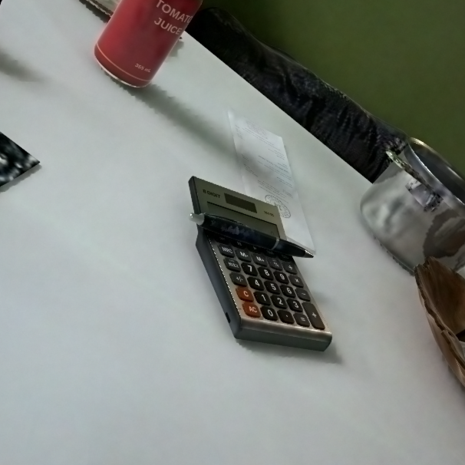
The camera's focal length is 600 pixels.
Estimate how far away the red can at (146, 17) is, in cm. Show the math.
Actual size ≈ 6.5 cm
Endpoints: (120, 0), (179, 38)
Size in pixels = sqrt((179 - 120)^2 + (38 - 0)^2) = 70 px
Depth = focal length * actual size / size in pixels = 600 * 6.5 / 70 = 55.7 cm
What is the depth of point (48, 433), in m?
0.272
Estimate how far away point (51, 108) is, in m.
0.484
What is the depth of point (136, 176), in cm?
49.2
